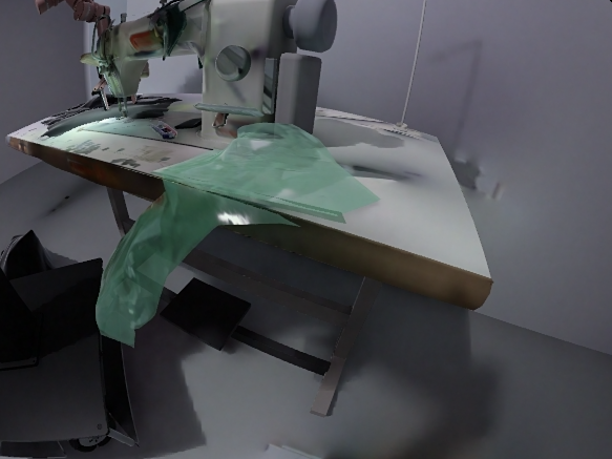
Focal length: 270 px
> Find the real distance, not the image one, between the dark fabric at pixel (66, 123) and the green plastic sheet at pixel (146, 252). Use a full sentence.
The vector from the dark fabric at pixel (66, 123) to the green plastic sheet at pixel (146, 252) has a length of 53.3 cm.
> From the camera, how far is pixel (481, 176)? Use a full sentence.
By my estimate, pixel (481, 176) is 82.4 cm from the camera.
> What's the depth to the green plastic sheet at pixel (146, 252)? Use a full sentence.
In camera coordinates, the green plastic sheet at pixel (146, 252) has a depth of 24.6 cm.
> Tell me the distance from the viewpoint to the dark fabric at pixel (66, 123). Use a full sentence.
From where the picture was taken, the dark fabric at pixel (66, 123) is about 42.7 cm away.
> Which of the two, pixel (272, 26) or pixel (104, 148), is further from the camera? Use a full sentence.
As for pixel (272, 26) and pixel (104, 148), the farther away is pixel (104, 148).
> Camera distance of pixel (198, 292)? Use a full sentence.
Seen from the camera, pixel (198, 292) lies at a depth of 94.3 cm.
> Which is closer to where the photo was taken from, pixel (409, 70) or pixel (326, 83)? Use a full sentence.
Between pixel (409, 70) and pixel (326, 83), the one closer to the camera is pixel (409, 70).
